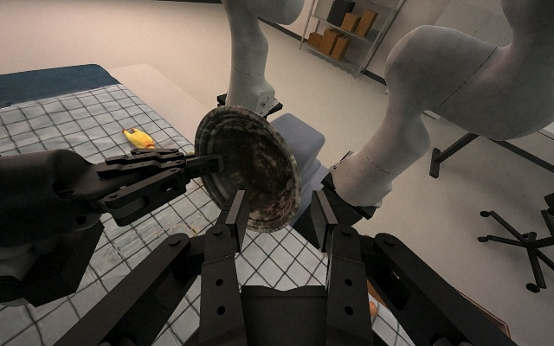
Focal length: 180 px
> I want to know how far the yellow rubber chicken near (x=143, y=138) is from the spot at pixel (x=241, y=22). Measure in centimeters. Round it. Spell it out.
forty centimetres
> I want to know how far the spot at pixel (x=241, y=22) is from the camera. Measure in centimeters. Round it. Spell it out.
forty-eight centimetres
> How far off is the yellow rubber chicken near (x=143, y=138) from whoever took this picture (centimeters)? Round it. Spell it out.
forty-seven centimetres
